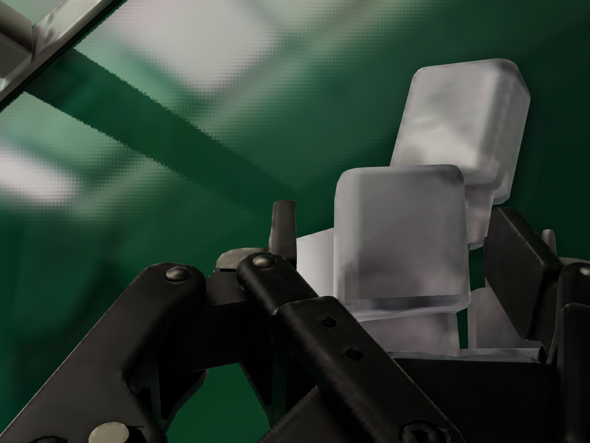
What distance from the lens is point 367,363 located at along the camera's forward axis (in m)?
0.086

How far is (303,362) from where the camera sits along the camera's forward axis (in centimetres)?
9.3

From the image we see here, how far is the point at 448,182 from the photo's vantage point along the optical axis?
168 mm

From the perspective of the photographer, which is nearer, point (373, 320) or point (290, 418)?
point (290, 418)

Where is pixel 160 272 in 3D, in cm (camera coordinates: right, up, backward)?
(-2.8, -1.1, -11.8)

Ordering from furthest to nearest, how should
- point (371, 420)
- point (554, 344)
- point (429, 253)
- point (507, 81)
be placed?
1. point (507, 81)
2. point (429, 253)
3. point (554, 344)
4. point (371, 420)

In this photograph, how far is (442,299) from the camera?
0.520 ft

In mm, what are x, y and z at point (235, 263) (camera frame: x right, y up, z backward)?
(-14, -10, -134)

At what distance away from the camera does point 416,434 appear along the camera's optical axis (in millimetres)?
75

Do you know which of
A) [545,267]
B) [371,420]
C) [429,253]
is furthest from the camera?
[429,253]

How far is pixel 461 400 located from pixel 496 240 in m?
0.082

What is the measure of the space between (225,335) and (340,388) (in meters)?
0.044

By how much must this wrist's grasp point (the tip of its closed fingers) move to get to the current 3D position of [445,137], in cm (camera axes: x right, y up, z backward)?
(2.3, 3.0, -2.1)

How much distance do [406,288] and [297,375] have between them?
6.6 centimetres

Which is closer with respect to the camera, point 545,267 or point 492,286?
point 545,267

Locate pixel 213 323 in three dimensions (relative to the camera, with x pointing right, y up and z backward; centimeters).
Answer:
(-1.7, -2.1, -11.8)

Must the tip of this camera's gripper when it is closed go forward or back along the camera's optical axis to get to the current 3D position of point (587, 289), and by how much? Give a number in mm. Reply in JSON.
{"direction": "back", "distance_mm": 56}

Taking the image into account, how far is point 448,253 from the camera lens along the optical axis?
0.162m

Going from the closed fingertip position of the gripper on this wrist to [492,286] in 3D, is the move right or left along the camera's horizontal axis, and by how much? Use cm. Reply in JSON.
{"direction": "right", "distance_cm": 2.8}

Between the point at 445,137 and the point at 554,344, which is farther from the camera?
the point at 445,137

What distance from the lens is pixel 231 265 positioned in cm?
13.3

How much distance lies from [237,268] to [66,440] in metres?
0.052

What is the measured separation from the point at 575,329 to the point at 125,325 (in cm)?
7.8

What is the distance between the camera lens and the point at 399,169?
0.170 metres

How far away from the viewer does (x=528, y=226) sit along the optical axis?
0.150 m

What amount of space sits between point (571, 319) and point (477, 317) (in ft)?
0.258

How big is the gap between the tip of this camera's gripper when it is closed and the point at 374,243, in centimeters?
1.2
